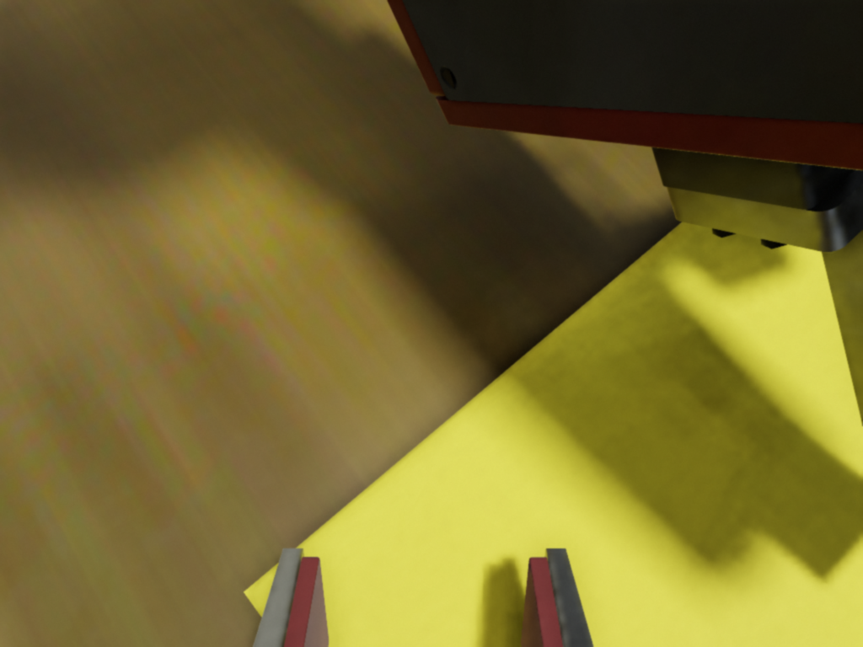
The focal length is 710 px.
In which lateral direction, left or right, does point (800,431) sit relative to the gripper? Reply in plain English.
For alignment with point (800,431), the direction of travel is right.
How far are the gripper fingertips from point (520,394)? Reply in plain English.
Distance from the claw tips to point (520,394) is estimated at 2.1 inches.
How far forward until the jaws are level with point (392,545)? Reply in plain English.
Along the tool axis, point (392,545) sits beyond the tool tip by 0.9 inches.
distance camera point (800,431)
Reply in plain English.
The depth at point (800,431) is 6.4 inches.
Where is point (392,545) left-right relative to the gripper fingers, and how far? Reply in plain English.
Centering the tool tip on point (392,545) calls for a sideways translation of 0.3 inches to the left.
